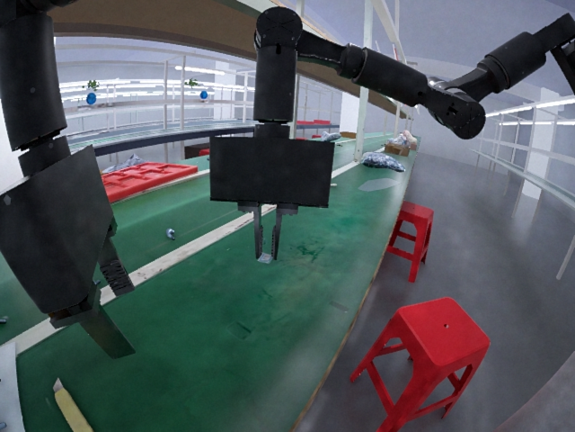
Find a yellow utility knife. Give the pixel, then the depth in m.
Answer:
[64,397], 0.146 m

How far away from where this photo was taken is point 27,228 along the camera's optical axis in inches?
3.15

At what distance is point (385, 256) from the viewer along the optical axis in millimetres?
1998

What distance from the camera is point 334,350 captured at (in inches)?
10.80

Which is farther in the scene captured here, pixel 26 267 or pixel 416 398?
pixel 416 398

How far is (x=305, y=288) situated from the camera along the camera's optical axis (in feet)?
1.26

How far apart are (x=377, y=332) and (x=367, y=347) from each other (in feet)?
0.43

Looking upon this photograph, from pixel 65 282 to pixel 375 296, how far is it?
5.417ft

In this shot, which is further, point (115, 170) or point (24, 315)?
point (115, 170)

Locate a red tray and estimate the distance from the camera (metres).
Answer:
(139, 181), 0.824 metres

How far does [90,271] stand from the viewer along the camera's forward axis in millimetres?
126

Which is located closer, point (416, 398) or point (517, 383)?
point (416, 398)

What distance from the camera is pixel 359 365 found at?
3.012 feet

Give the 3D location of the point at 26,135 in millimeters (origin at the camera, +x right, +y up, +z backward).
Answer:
(-162, 50, -96)

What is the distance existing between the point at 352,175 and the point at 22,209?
1.12 m

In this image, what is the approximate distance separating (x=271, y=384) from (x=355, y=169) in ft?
3.76

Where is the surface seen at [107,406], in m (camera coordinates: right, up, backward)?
(-0.181, -0.191, -0.163)

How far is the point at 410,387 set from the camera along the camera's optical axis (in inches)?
23.86

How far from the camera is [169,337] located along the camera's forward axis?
26.8 cm
